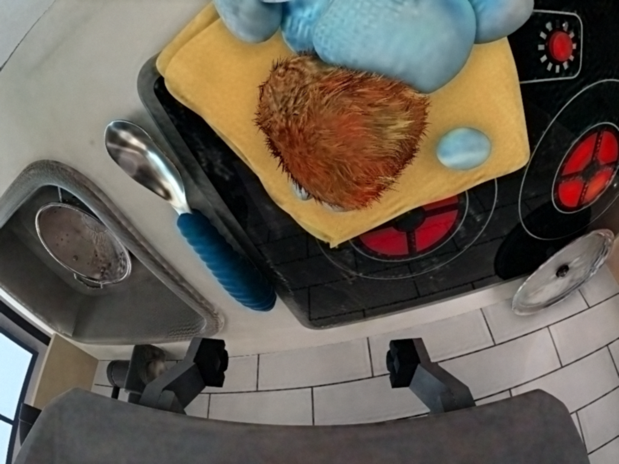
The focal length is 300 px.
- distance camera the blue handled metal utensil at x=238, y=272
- Depth: 5.4in.
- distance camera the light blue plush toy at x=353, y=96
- Depth: 2.2in.
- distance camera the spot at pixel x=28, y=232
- Depth: 8.8in.
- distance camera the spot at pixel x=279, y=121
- Depth: 2.6in.
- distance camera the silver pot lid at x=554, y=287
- Depth: 6.7in.
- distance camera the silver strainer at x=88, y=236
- Depth: 8.8in.
